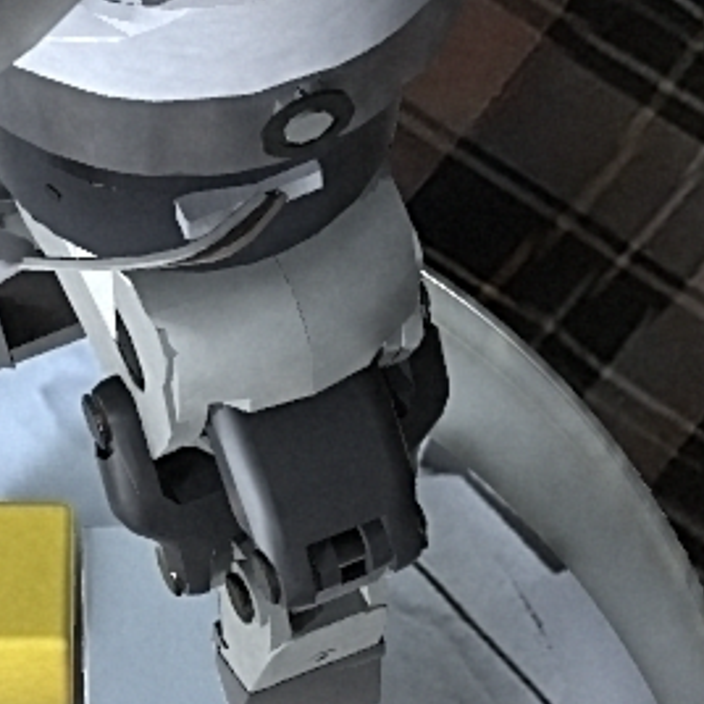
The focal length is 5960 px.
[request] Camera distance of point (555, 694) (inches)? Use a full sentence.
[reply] Measured from the camera, point (555, 694) is 39.1in away.
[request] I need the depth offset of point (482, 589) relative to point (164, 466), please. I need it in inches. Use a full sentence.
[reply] Along the optical axis, point (482, 589) is offset behind point (164, 466) by 7.2in.
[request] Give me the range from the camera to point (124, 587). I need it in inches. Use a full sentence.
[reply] Measured from the camera, point (124, 587) is 38.4in away.
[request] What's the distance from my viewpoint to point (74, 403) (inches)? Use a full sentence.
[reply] Point (74, 403) sits 40.0in from the camera.
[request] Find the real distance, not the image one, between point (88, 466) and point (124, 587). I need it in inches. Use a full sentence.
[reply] Point (88, 466) and point (124, 587) are 1.7in apart.
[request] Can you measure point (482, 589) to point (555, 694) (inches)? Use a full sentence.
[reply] In the real scene, point (482, 589) and point (555, 694) are separated by 0.9in, point to point.
